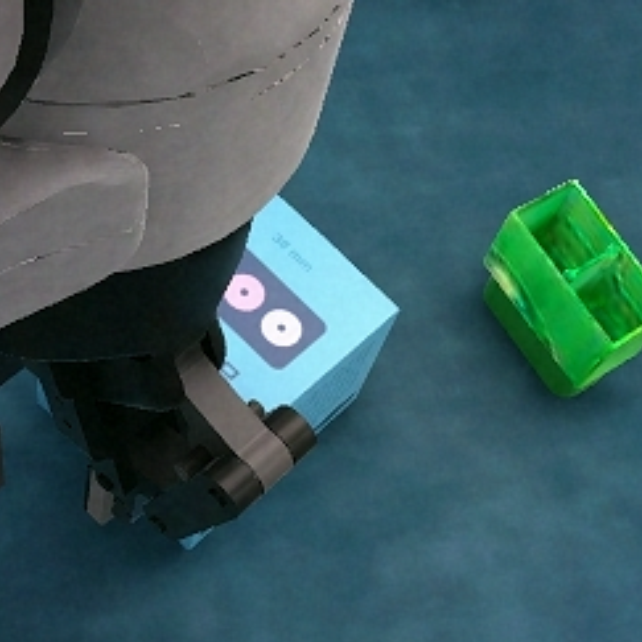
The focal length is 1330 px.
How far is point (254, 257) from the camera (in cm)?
41.8
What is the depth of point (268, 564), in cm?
45.3
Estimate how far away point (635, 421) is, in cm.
51.4
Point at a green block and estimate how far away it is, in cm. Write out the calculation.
Pixel: (595, 299)
Edges: (510, 213), (621, 361)
Apparent span = √((621 − 510)² + (361 − 213)²) = 185 px
Real span ≈ 6.7 cm
Depth = focal length × real span ÷ apparent span = 1330 × 6.7 ÷ 185 = 48.2 cm
